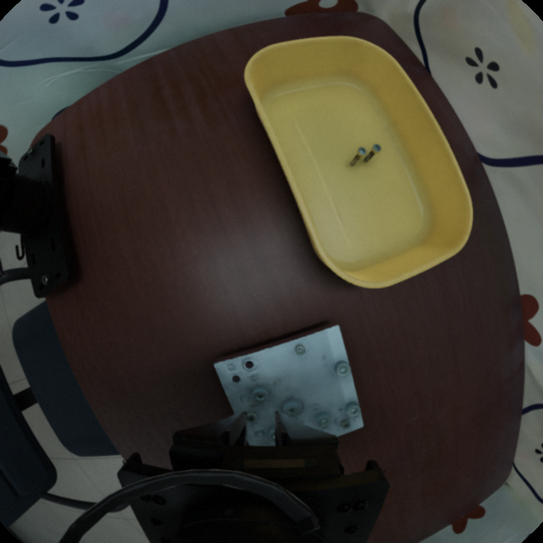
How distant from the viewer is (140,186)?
23.3 cm

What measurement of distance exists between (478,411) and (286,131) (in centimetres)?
44.9

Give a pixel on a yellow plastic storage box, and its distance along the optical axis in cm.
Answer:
(399, 217), 23.6 cm

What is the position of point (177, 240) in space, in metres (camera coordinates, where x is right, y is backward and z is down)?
(-0.091, -0.234, -0.031)

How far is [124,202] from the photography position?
23.3cm

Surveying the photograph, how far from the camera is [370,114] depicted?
23.5cm

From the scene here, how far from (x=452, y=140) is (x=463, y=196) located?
5.16 inches

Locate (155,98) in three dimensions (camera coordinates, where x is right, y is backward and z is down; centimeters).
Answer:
(-13.9, -23.3, -20.6)

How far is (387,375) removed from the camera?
9.41 inches

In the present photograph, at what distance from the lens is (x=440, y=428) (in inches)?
9.50

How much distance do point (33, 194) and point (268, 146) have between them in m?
0.253

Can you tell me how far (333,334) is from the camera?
0.202 metres

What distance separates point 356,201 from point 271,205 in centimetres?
8.4

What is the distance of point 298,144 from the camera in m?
0.234

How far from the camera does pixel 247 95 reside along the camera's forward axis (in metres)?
0.235
